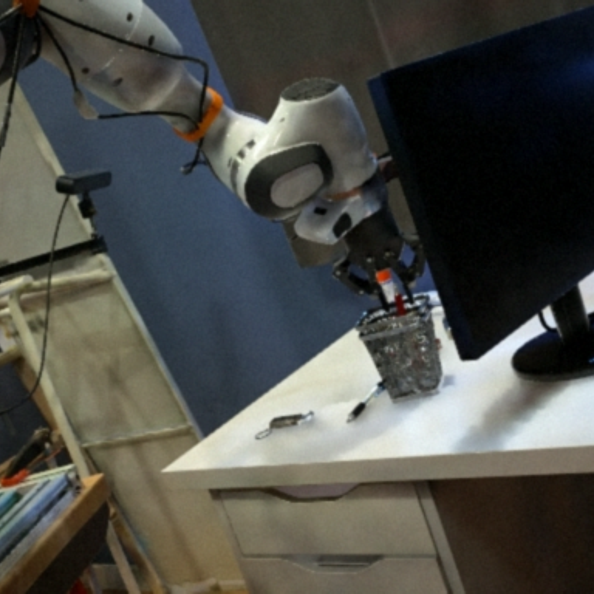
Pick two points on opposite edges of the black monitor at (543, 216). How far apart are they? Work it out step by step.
True span ≈ 42.8 cm
Opposite edges: (487, 38), (593, 374)
Span in pixels = √((593 − 487)² + (374 − 38)²) = 352 px
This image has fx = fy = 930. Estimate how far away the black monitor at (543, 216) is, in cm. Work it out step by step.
Distance = focal length × true span / span in pixels = 930 × 42.8 / 352 = 113.1 cm
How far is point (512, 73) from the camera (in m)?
1.127
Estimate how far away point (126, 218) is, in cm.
228.5
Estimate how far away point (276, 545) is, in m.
1.315
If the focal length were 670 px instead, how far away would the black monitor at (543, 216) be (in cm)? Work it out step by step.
Distance = focal length × true span / span in pixels = 670 × 42.8 / 352 = 81.5 cm
